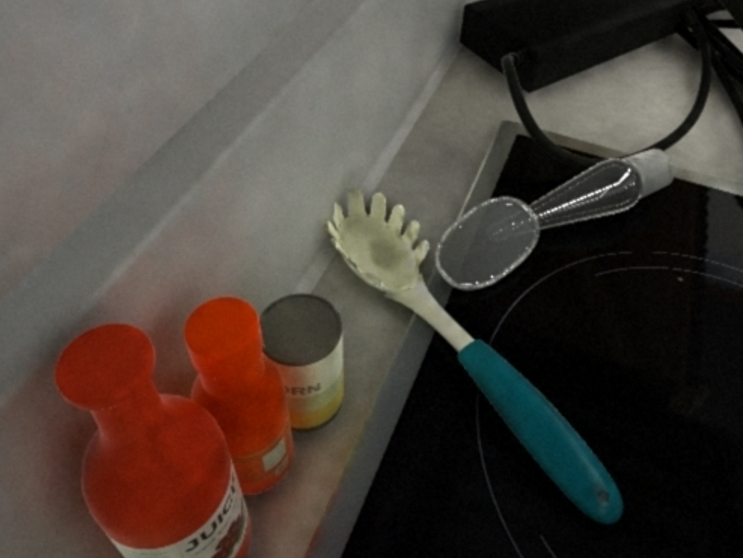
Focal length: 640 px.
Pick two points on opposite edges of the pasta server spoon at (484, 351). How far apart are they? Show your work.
Actual span ~ 15.9 cm
Endpoints: (348, 207), (619, 493)
Span in the image = sqrt((619 - 348)**2 + (493 - 207)**2) = 394 px
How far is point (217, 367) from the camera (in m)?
0.161
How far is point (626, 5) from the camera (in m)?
0.417
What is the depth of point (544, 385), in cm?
24.3
